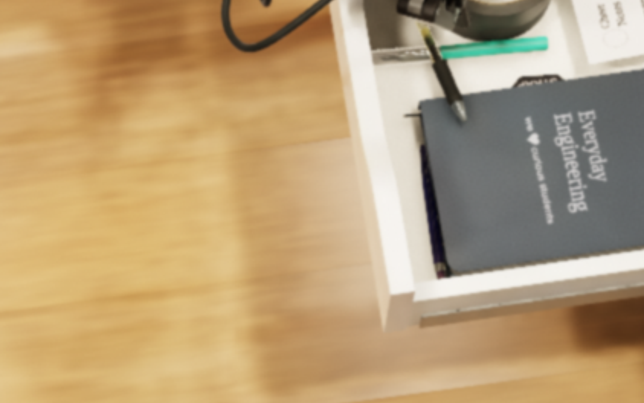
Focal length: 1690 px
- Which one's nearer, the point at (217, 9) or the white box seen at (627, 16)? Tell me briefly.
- Should be the white box seen at (627, 16).
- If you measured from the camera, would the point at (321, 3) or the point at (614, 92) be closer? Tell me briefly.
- The nearer one is the point at (321, 3).
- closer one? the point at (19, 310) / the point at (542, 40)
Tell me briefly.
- The point at (542, 40) is the nearer one.
